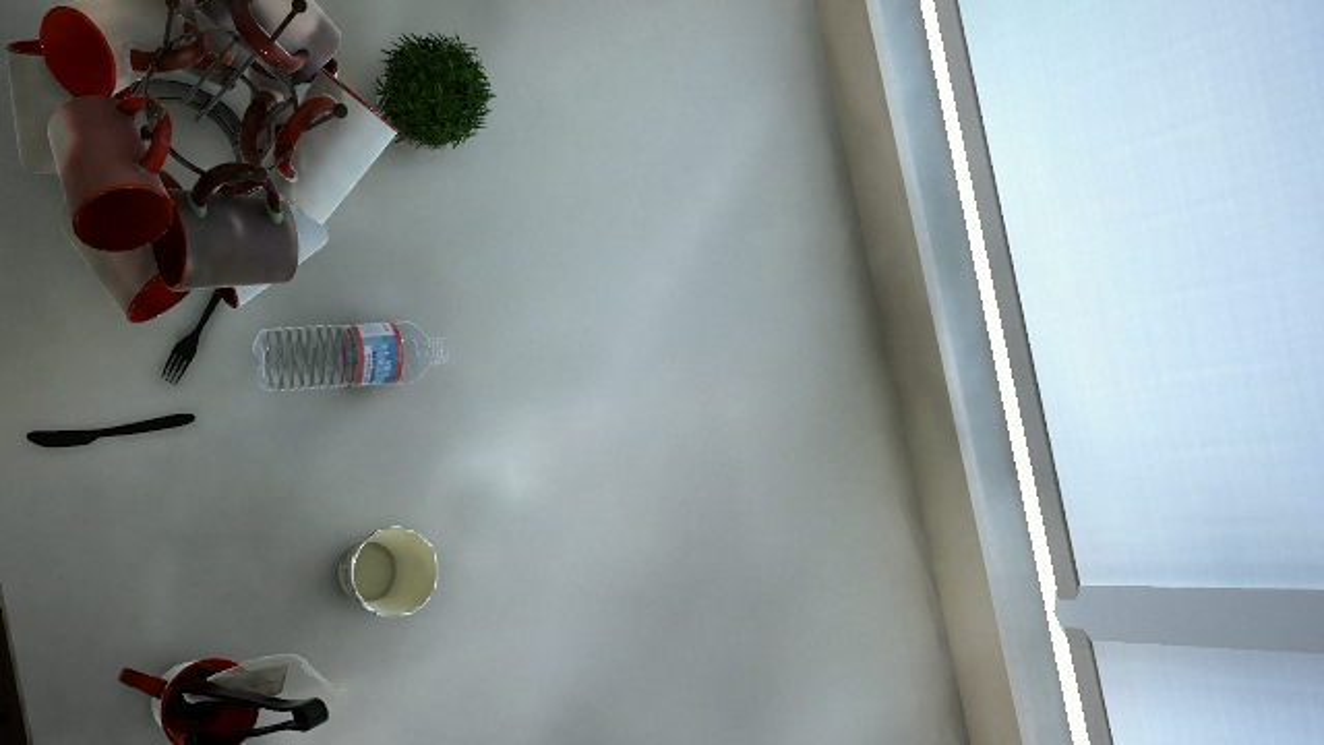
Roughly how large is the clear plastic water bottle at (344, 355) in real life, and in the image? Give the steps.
Actual size ≈ 19.9 cm
Endpoints: (252, 360), (448, 350)
Size in the image = sqrt((448 - 252)^2 + (360 - 350)^2) = 196 px
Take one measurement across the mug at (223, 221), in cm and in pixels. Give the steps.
Actual size ≈ 11.0 cm
Endpoints: (219, 163), (228, 287)
Size in the image = sqrt((228 - 219)^2 + (287 - 163)^2) = 124 px
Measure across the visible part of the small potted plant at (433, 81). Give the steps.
Actual size ≈ 12.3 cm
Endpoints: (431, 33), (437, 148)
Size in the image = sqrt((437 - 431)^2 + (148 - 33)^2) = 115 px
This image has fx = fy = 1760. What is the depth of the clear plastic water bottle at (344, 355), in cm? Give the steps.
Distance from the camera = focal length * actual size / size in the image = 1760 * 19.9 / 196 = 178.7 cm
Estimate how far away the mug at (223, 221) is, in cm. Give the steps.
Distance from the camera = focal length * actual size / size in the image = 1760 * 11.0 / 124 = 156.1 cm
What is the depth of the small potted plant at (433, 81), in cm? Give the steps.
Distance from the camera = focal length * actual size / size in the image = 1760 * 12.3 / 115 = 188.2 cm
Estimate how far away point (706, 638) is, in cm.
197.2
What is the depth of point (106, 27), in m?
1.471
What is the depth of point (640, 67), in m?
2.009
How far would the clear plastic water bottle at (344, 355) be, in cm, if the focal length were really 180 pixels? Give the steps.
Distance from the camera = focal length * actual size / size in the image = 180 * 19.9 / 196 = 18.3 cm
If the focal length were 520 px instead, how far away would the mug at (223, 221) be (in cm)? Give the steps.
Distance from the camera = focal length * actual size / size in the image = 520 * 11.0 / 124 = 46.1 cm
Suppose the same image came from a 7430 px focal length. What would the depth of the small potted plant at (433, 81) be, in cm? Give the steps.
Distance from the camera = focal length * actual size / size in the image = 7430 * 12.3 / 115 = 794.7 cm
